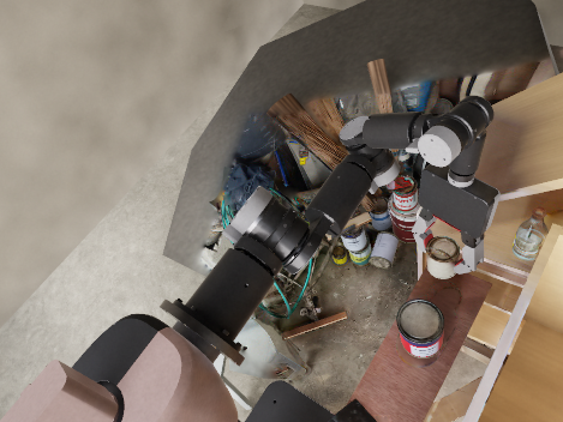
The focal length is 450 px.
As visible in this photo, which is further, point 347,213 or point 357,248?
point 357,248

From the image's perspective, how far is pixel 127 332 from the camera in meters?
0.67

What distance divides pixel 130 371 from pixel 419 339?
657 millimetres

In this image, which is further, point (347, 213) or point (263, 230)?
point (347, 213)

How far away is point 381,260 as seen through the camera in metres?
2.04

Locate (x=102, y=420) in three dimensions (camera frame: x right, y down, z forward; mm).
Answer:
(-187, 219, 465)

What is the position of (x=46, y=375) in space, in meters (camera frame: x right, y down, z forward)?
(-0.251, 0.176, 0.475)

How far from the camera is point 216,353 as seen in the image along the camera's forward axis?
0.72 metres

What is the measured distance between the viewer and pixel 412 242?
6.989ft

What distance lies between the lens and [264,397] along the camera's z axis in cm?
167.7

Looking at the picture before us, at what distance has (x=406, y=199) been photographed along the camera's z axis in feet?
6.25

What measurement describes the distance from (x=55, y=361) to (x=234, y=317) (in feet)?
0.95

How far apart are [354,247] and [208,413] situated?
1421mm

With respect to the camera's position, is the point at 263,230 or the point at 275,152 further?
the point at 275,152

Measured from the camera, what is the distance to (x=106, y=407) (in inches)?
18.44

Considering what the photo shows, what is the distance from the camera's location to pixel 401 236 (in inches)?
83.36

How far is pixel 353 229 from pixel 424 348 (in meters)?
0.95
